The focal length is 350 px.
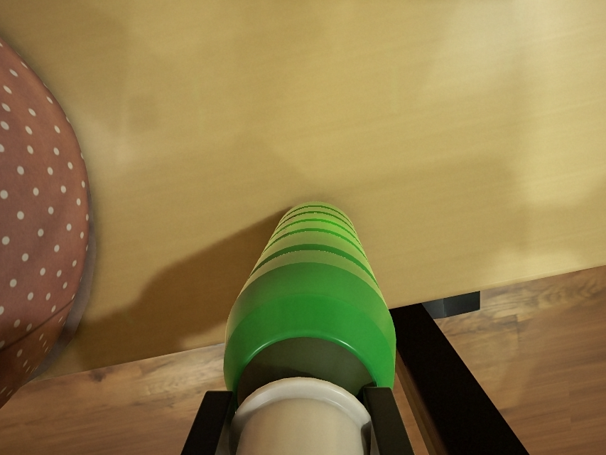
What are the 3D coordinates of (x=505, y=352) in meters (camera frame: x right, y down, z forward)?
(0.479, 0.295, 0.819)

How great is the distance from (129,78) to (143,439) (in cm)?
93.8

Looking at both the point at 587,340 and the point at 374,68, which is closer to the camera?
the point at 374,68

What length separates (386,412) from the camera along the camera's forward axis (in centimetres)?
8.2

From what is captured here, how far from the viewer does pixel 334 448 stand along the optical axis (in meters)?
0.067

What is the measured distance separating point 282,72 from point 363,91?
0.199ft

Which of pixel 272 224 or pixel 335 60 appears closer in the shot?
pixel 335 60

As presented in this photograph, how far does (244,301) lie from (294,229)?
6.5 centimetres

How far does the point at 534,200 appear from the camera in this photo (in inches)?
10.87

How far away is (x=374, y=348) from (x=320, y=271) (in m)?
0.029

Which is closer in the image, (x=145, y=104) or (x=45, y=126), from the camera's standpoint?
(x=45, y=126)

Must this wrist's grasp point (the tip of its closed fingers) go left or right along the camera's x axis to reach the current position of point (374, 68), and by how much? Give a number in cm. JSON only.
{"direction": "right", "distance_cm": 5.2}

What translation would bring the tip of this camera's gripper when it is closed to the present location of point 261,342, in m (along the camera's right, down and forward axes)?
(-0.010, -0.020, 0.001)

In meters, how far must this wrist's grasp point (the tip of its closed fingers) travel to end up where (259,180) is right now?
0.201

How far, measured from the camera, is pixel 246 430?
7.7 cm

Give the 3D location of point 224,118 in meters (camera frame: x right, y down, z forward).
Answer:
(-0.058, -0.081, 0.260)

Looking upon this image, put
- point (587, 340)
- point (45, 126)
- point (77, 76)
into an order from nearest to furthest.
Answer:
point (45, 126) < point (77, 76) < point (587, 340)

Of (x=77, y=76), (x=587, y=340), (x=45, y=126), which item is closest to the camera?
(x=45, y=126)

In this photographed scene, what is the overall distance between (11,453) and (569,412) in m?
1.407

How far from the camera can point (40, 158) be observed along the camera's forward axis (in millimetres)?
222

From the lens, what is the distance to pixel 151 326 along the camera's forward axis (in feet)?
0.996

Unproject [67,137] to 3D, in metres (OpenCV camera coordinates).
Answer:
(-0.168, -0.064, 0.251)

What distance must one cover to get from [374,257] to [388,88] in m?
0.131

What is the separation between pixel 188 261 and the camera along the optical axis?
11.37 inches

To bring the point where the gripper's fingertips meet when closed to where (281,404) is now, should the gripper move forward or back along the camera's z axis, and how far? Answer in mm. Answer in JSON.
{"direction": "back", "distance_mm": 18}

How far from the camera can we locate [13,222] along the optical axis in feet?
0.666

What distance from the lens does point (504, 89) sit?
25.5cm
